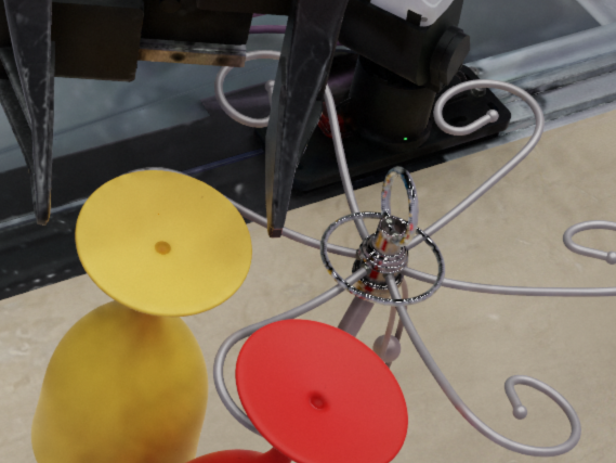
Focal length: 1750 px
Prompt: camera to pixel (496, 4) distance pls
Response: The distance between the lens and pixel (496, 4) is 1.478 m.

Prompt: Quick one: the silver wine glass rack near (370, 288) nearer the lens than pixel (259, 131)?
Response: Yes.

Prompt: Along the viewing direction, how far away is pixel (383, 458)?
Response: Pixel (383, 458) has a depth from the camera of 0.695 m.

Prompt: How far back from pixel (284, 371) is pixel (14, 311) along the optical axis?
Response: Pixel (14, 311) is more remote from the camera than pixel (284, 371) by 0.443 m.

